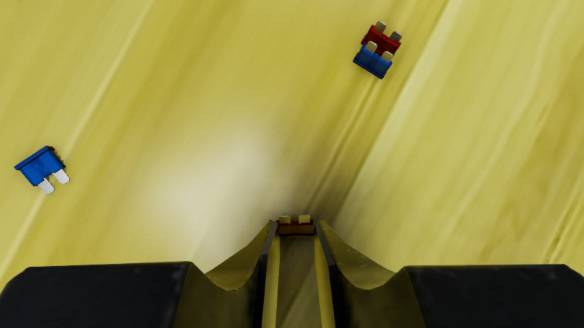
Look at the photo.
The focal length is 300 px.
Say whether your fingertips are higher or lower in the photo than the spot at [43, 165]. Lower
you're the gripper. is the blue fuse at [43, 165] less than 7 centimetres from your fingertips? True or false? False
